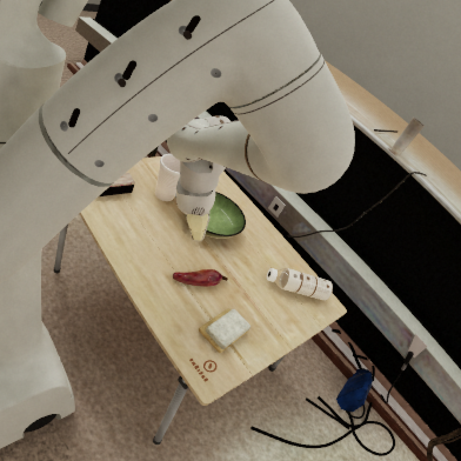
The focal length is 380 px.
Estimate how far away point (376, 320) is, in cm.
144.0
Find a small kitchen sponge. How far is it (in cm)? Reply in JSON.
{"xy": [235, 328], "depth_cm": 90.9}
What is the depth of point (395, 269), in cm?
146.3
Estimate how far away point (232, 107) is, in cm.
32.6
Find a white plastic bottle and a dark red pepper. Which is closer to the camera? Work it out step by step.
White plastic bottle: pixel (320, 287), depth ≈ 111.3 cm
Dark red pepper: pixel (214, 276), depth ≈ 98.0 cm
Compare the depths: 98.0 < 111.3
Answer: dark red pepper
